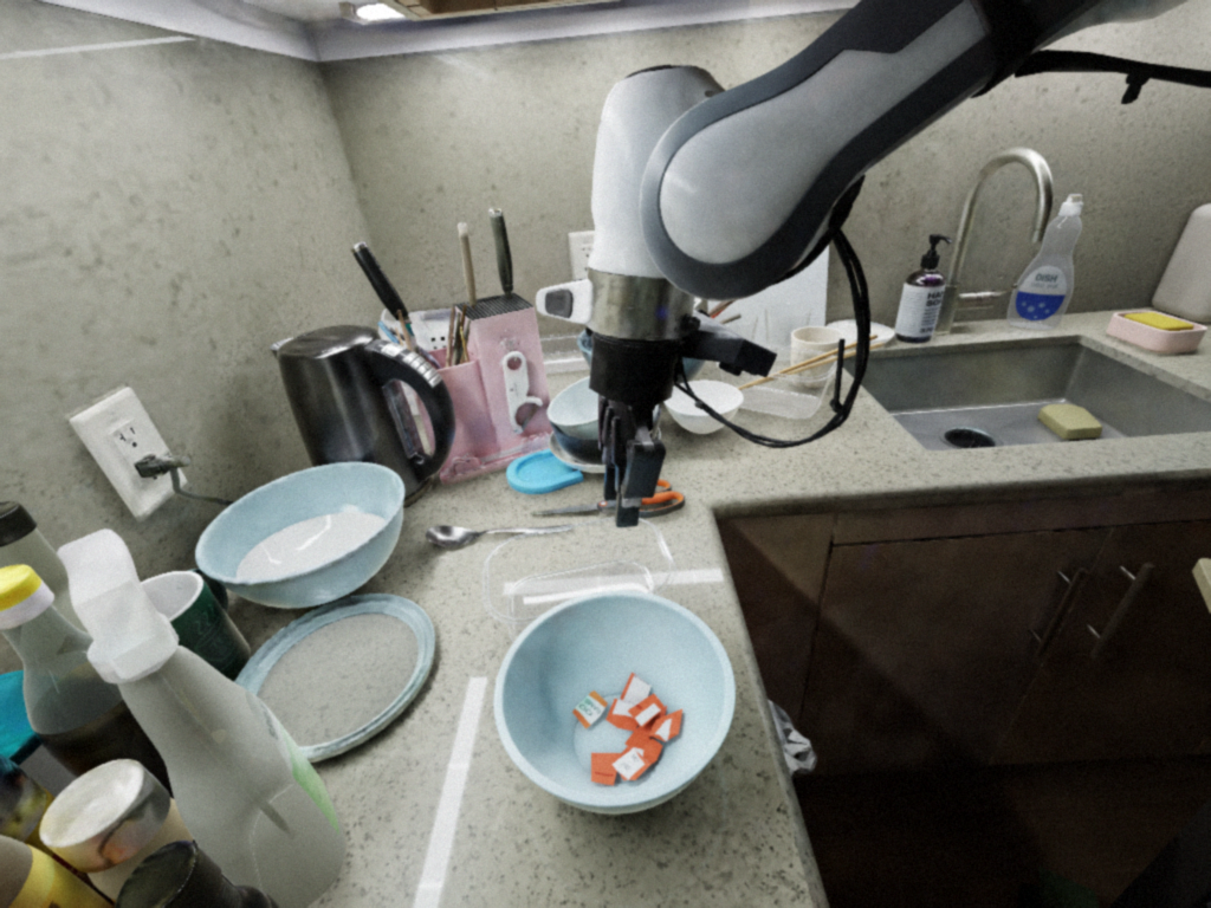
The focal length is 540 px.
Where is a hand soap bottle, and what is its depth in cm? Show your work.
Pixel: (919, 328)
Edge pixels: (910, 342), (928, 268)
Size in pixels = sqrt((928 - 910)^2 + (342 - 268)^2) = 76 px
Real size ≈ 14.8 cm
Depth = focal length * real size / size in pixels = 540 * 14.8 / 76 = 105.2 cm
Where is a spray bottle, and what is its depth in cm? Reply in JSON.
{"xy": [266, 804], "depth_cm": 32.3}
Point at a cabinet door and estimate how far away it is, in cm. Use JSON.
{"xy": [941, 657], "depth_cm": 93.5}
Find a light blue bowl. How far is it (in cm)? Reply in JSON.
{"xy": [233, 546], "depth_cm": 62.6}
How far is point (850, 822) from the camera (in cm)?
114.5
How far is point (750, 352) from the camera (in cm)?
41.9
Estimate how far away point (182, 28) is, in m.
0.647
